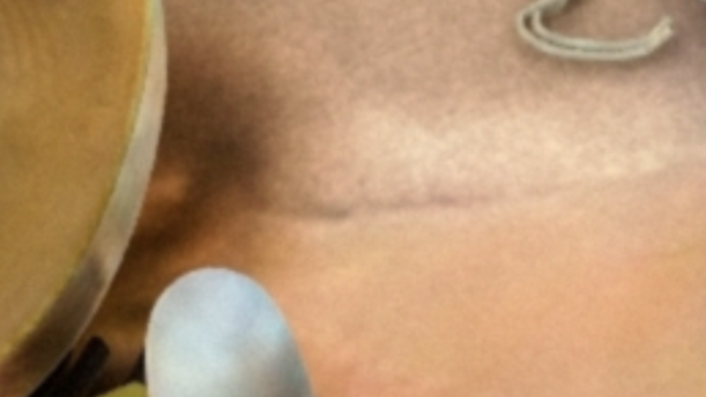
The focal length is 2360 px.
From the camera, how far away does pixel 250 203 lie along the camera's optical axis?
675 millimetres

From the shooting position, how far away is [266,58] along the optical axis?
713 millimetres

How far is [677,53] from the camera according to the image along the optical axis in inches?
27.59

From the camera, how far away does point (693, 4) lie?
714 millimetres

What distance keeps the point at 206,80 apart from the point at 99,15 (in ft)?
0.142

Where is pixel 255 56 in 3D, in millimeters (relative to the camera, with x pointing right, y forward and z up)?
(-29, 714, 43)

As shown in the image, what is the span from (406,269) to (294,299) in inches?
1.27

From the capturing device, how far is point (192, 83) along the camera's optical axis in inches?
27.91

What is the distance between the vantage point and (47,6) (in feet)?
2.239

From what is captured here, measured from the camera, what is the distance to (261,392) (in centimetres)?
49.9

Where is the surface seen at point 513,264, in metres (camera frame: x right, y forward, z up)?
(0.044, 0.652, -0.018)

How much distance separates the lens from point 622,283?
645mm

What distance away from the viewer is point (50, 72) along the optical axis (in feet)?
2.161

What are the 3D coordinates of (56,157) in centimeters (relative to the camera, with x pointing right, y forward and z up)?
(-8.0, 63.9, 1.1)
